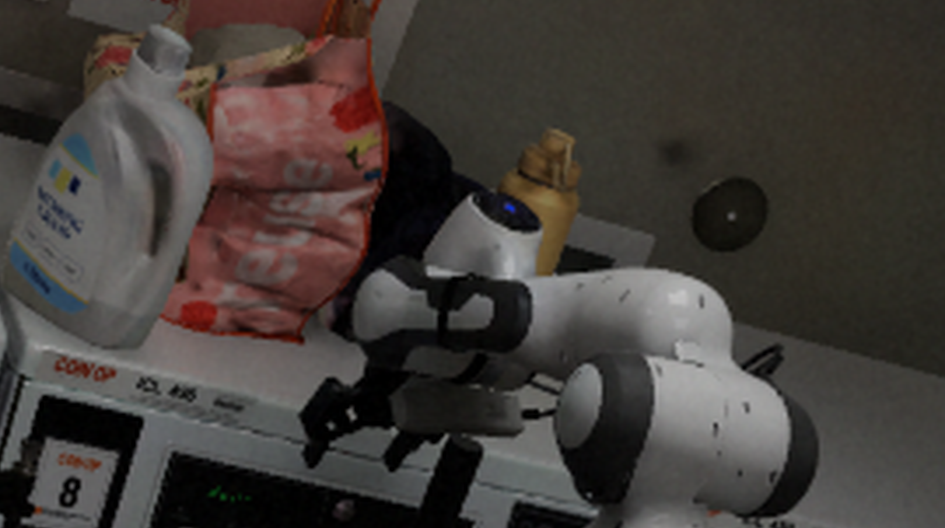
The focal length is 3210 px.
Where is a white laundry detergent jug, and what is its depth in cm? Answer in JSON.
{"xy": [124, 152], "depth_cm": 312.1}
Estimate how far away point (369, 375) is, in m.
3.007
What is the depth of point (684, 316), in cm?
255.3
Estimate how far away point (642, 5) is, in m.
4.007
